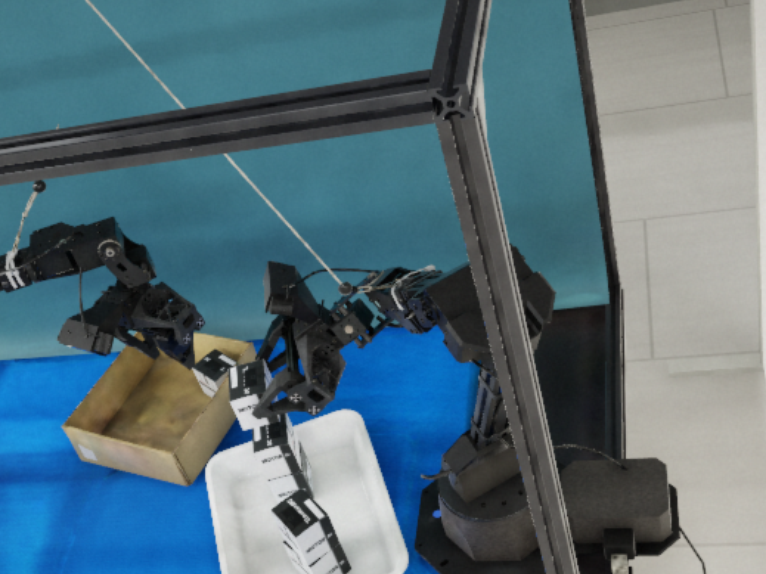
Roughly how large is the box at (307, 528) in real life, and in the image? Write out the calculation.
Actual span ≈ 7.9 cm
Opposite edges: (285, 498), (325, 553)
Span in the image = √((325 − 285)² + (553 − 498)²) = 68 px
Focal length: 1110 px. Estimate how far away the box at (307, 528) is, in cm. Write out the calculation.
Depth = focal length × actual span ÷ span in the image = 1110 × 7.9 ÷ 68 = 129.0 cm
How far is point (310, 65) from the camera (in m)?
1.396
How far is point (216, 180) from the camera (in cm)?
155.4
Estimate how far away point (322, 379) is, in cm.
128.6
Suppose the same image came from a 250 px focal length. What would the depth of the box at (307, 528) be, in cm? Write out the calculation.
Depth = focal length × actual span ÷ span in the image = 250 × 7.9 ÷ 68 = 29.0 cm
